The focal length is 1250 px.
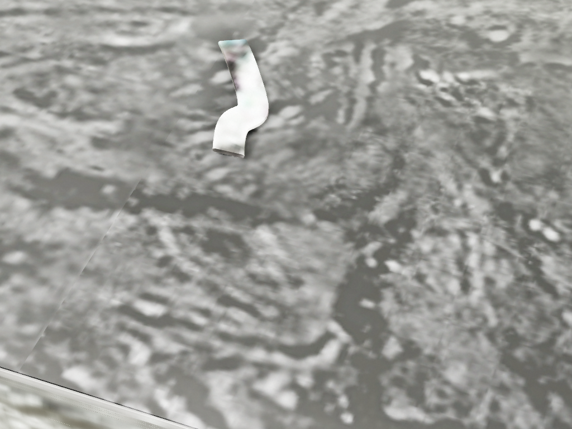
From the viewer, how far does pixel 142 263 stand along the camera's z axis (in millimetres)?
553

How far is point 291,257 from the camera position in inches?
21.81

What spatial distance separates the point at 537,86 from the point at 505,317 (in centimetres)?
15.1

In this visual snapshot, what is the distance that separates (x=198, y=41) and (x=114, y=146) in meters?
0.09

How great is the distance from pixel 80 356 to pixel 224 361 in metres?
0.06

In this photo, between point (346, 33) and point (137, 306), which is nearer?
point (137, 306)

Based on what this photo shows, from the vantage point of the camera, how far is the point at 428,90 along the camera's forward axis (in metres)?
0.63

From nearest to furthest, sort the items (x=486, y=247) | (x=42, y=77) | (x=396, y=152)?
(x=486, y=247), (x=396, y=152), (x=42, y=77)

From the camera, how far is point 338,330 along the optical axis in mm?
525

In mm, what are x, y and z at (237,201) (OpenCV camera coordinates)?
(-22, -6, 578)

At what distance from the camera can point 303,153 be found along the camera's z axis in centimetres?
59.9

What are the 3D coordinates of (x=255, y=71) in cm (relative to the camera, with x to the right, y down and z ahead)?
(-1.5, -7.2, 63.4)

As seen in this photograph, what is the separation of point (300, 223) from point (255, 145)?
0.182 ft

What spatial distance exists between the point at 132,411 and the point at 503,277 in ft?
0.56

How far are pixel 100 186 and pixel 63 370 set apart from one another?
0.347 feet

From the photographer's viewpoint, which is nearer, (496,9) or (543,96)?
(543,96)

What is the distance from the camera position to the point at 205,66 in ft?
2.11

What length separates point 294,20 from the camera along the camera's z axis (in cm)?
67.0

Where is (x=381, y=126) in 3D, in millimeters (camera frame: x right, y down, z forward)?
(47, -43, 611)

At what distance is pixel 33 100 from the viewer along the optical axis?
628 mm

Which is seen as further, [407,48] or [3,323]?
[407,48]

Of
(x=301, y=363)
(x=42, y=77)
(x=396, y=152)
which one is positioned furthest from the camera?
(x=42, y=77)

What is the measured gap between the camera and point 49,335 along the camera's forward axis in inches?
20.71
